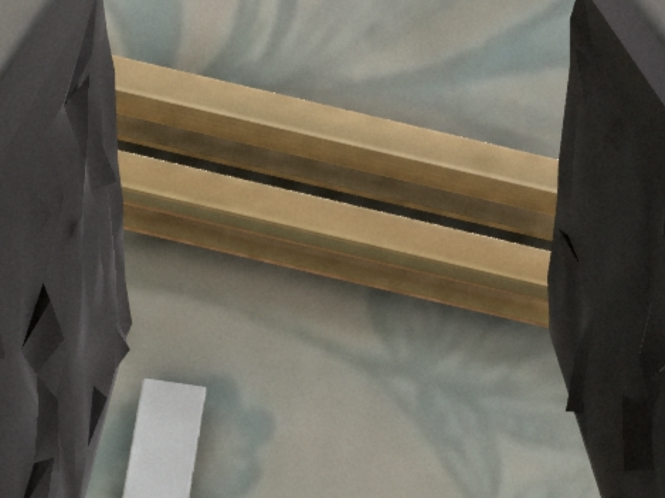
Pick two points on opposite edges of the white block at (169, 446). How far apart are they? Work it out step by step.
Real size ≈ 1.1 cm
Edge pixels: (132, 440), (196, 451)
Size in pixels = √((196 - 132)² + (451 - 440)²) = 65 px
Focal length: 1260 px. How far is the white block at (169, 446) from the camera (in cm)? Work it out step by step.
Distance = focal length · real size / size in pixels = 1260 · 1.1 / 65 = 21.3 cm
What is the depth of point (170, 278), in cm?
21.4
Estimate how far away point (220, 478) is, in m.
0.207
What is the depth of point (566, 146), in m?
0.075
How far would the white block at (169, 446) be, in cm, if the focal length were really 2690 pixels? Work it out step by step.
Distance = focal length · real size / size in pixels = 2690 · 1.1 / 65 = 45.5 cm
